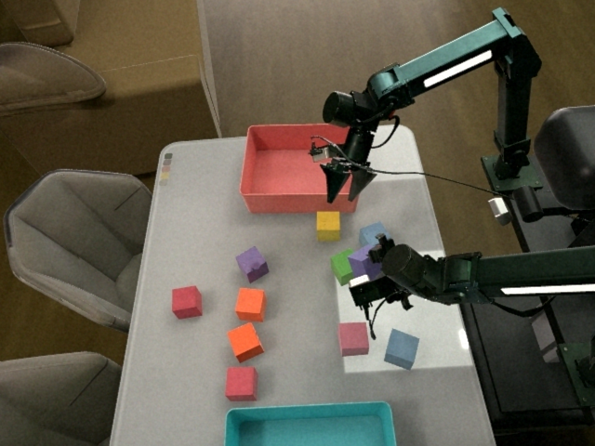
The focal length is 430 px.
How much distance separates the camera from the purple block seen at x=251, y=258? 1.076 meters
distance camera the pink block seen at x=355, y=332 0.955 meters
Need the closer of the orange block seen at x=243, y=339 and the yellow block seen at x=331, y=228 to the camera. The orange block
Camera-wise, the point at x=97, y=378 or the point at x=442, y=129, which is closer? The point at x=97, y=378
For this image, determine the depth of the point at x=48, y=198. 1.168 meters
What's the camera's distance to the blue block seen at x=401, y=349? 0.928 meters
How far is it from the pink block seen at x=355, y=332 over to the yellow block seen at x=331, y=228? 0.280 meters
What is the depth value of the point at x=433, y=289? 0.718 meters
